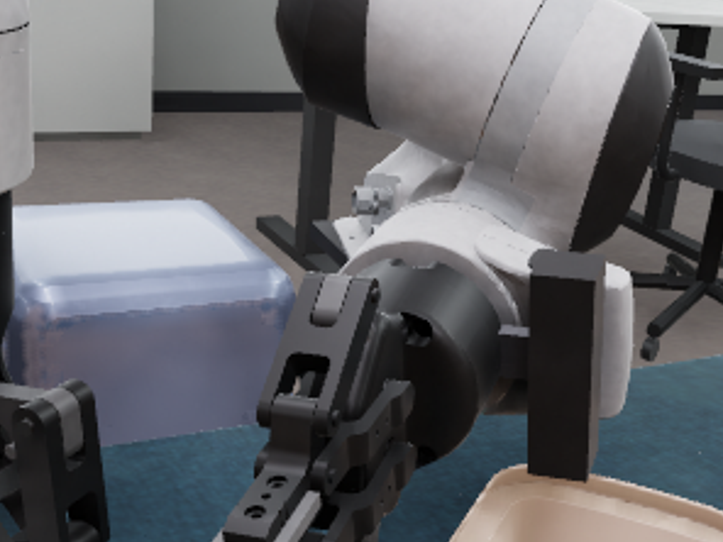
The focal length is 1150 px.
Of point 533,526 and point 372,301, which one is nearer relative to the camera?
point 372,301

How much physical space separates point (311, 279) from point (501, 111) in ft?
0.470

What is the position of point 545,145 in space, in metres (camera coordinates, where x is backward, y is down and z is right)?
(-0.489, -0.053, 0.079)

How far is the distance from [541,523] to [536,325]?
0.138 meters

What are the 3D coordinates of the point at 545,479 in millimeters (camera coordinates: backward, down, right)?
(-542, 100, 88)

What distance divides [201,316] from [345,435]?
0.461m

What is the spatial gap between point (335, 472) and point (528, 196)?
192 mm

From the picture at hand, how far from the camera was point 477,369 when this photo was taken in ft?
1.434

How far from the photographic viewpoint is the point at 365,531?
1.294 feet

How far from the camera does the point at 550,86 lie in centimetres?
48.1

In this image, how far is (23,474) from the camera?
1.163ft

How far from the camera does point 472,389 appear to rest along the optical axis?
43.4 centimetres

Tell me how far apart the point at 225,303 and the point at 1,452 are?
44.6 cm

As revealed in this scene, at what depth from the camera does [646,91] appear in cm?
48.5

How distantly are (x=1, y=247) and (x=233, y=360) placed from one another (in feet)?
1.621

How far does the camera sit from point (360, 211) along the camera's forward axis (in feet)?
3.093

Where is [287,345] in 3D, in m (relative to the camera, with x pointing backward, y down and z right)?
(-0.378, 0.025, -0.024)

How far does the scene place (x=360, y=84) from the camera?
51.0cm

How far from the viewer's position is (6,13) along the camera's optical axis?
1.091ft
